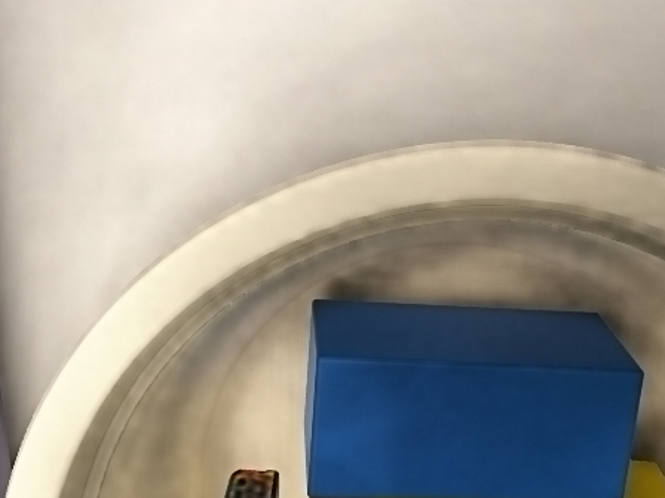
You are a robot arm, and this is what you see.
what depth is the long blue block located at column 389, row 436 at
In centimeters, please. Answer in a sentence.
The long blue block located at column 389, row 436 sits 19.3 cm from the camera.
Using depth, how far is the spot at pixel column 118, row 25 from the long blue block located at column 389, row 436, in centimeters? Answer in a sentence.
The segment joining the spot at pixel column 118, row 25 and the long blue block located at column 389, row 436 has a length of 9.6 cm.
Let me check the distance from the spot at pixel column 201, row 186 to the spot at pixel column 474, row 417. In centimeters, please. Answer in a sentence.
The Euclidean distance from the spot at pixel column 201, row 186 to the spot at pixel column 474, row 417 measures 7.2 cm.
In the actual world, the spot at pixel column 20, row 460 is how far from the spot at pixel column 463, row 92, in centimeters? Answer in a sentence.
The Euclidean distance from the spot at pixel column 20, row 460 to the spot at pixel column 463, row 92 measures 10.9 cm.
Compute the depth of the spot at pixel column 319, row 100 in camera coordinates. In centimeters, please. Answer in a sentence.
The camera sees the spot at pixel column 319, row 100 at a depth of 21.6 cm.
Distance of the spot at pixel column 201, row 186 from the lens, in centimeters? Answer in a sentence.
The distance between the lens and the spot at pixel column 201, row 186 is 22.0 cm.
